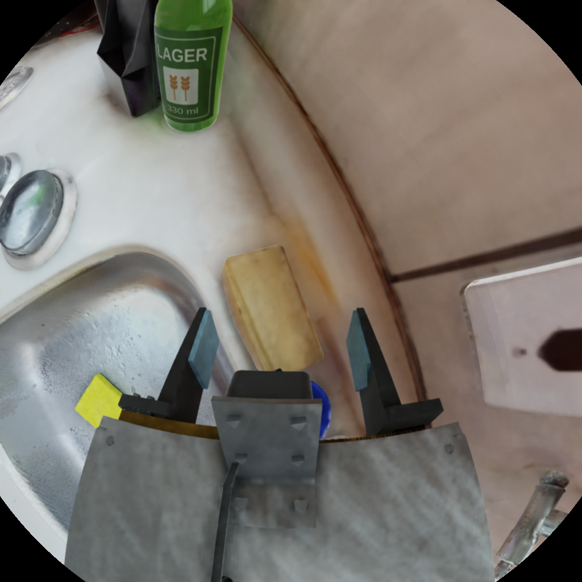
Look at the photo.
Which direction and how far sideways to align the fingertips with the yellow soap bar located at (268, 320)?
9 millimeters to the left
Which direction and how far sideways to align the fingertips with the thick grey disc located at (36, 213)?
215 millimeters to the left
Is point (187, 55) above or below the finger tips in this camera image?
above
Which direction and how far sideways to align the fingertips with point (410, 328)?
94 millimeters to the right
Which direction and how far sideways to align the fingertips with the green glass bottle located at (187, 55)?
69 millimeters to the left
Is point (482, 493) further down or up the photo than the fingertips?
down
